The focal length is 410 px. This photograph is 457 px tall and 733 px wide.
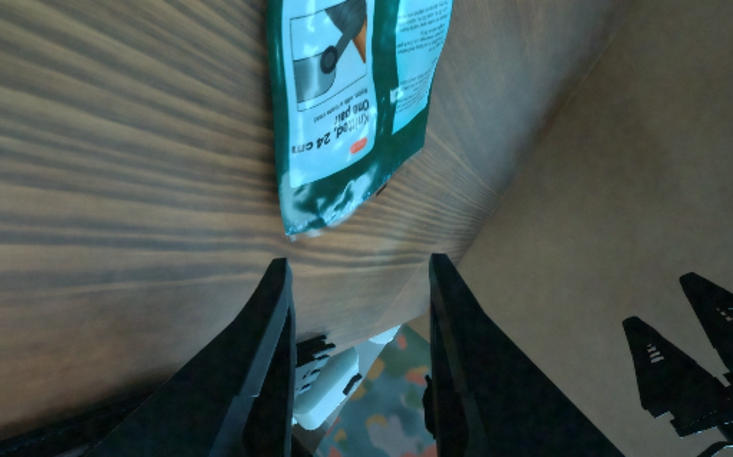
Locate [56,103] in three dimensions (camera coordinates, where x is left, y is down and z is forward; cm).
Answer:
(9.6, -3.9, 12.7)

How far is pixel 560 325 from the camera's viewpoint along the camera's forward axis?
2.268 feet

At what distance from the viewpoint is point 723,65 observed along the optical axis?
620 mm

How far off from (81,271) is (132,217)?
0.097 ft

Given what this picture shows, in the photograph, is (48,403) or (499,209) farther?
(499,209)

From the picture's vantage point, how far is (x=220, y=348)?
85 millimetres

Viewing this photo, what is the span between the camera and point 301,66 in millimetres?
172

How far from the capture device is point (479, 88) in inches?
14.81

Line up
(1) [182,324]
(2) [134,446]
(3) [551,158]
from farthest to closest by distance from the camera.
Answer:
(3) [551,158] → (1) [182,324] → (2) [134,446]

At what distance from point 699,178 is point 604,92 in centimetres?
19.9

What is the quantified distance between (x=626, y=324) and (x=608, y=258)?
308 millimetres

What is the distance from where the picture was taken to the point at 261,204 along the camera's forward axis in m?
0.23

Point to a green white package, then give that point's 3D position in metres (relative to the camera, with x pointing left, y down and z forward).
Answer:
[323, 32], at (0.018, -0.082, 0.171)

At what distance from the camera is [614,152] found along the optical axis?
0.68m

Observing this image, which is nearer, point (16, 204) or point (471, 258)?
point (16, 204)

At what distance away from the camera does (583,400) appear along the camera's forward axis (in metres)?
0.67

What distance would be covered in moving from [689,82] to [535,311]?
0.43m

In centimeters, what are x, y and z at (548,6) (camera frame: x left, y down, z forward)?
(-17.4, -21.2, 39.2)
